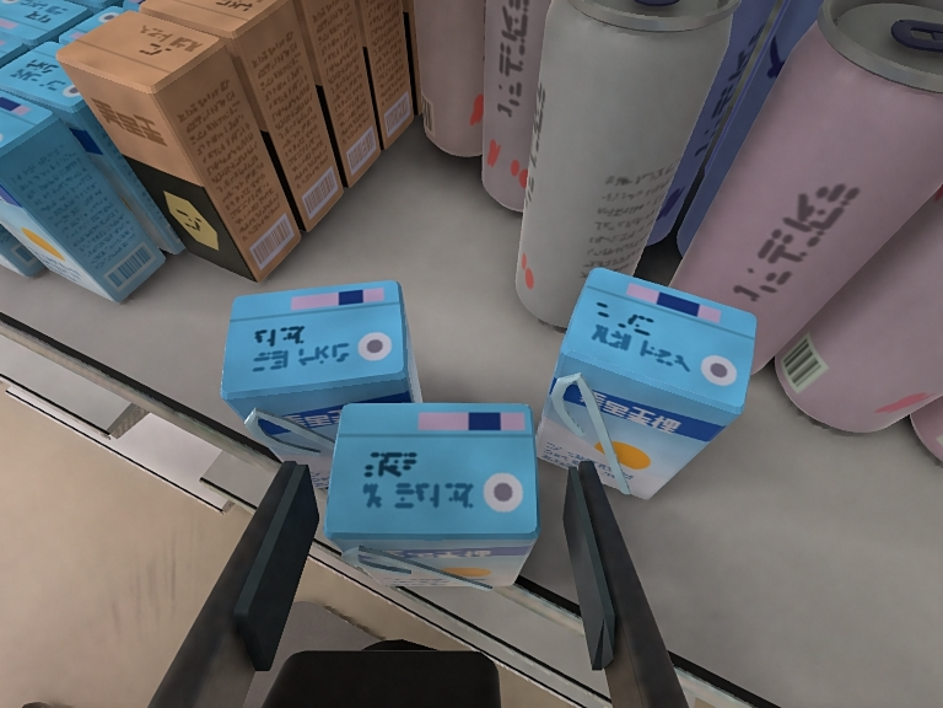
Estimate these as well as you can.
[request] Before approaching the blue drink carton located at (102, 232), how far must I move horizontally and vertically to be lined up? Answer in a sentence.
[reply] Move 6.4in left and 1.3in up to align with the blue drink carton located at (102, 232).
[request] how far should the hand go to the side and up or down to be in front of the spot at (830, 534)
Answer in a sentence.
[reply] Jog 5.9in right and 2.3in down.
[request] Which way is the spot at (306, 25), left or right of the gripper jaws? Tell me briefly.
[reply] Left.
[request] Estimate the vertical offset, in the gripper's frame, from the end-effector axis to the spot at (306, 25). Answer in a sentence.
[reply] Move 4.6in up.
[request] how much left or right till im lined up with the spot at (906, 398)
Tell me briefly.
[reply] Roughly 6.7in right.
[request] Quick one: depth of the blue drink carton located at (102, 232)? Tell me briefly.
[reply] Maybe 9.3in.
